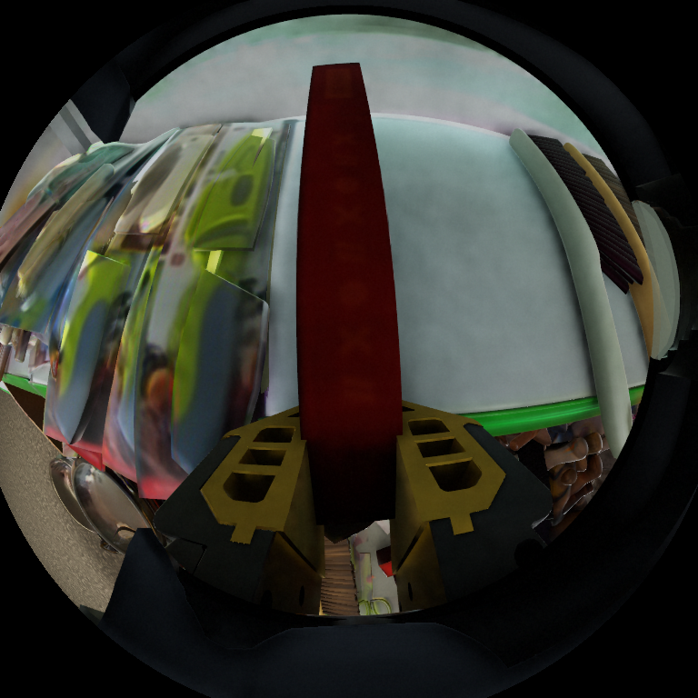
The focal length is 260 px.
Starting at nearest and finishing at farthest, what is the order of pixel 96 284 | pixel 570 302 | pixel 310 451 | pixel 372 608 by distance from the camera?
pixel 310 451, pixel 96 284, pixel 570 302, pixel 372 608

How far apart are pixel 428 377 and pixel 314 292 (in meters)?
0.077

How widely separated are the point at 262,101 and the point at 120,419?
32.0 cm

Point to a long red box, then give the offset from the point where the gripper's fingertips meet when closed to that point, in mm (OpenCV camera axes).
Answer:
(342, 471), offset (-3, 10, -33)

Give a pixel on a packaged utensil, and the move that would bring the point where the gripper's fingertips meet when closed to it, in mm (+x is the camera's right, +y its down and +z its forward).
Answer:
(85, 224), offset (-203, -118, 10)

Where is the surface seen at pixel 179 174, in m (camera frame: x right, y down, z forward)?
(-0.134, -0.137, 0.140)

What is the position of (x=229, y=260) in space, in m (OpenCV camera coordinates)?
(-0.069, -0.052, 0.133)

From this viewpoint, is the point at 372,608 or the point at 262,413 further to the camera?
the point at 372,608

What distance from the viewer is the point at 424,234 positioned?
145 millimetres

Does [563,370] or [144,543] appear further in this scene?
[563,370]

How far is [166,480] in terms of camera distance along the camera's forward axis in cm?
9.1

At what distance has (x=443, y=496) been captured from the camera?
1.56 inches

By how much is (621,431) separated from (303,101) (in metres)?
0.394

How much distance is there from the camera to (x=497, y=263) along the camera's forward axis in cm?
13.9

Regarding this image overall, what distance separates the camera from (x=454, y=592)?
0.075 ft

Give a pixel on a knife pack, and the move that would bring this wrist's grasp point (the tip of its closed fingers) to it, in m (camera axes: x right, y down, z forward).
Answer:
(190, 354), offset (-0.074, -0.020, 0.007)

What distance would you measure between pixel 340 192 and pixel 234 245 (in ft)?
0.294

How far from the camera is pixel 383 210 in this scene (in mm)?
69

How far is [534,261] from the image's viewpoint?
14.0cm

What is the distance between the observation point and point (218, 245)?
0.424 ft
